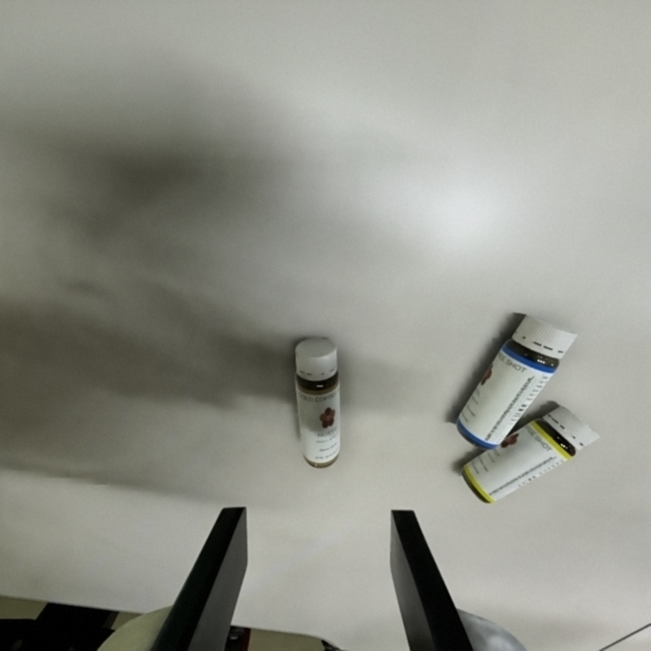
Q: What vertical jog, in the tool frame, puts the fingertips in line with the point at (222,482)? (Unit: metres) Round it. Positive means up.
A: -0.06
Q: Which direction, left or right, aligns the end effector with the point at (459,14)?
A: right
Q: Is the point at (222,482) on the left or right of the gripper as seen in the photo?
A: left
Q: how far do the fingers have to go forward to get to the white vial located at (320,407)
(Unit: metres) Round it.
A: 0.05
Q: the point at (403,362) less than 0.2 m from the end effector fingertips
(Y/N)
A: Y
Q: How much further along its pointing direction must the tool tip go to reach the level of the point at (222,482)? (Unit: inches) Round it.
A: 4
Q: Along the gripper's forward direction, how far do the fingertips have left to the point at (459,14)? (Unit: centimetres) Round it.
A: 2
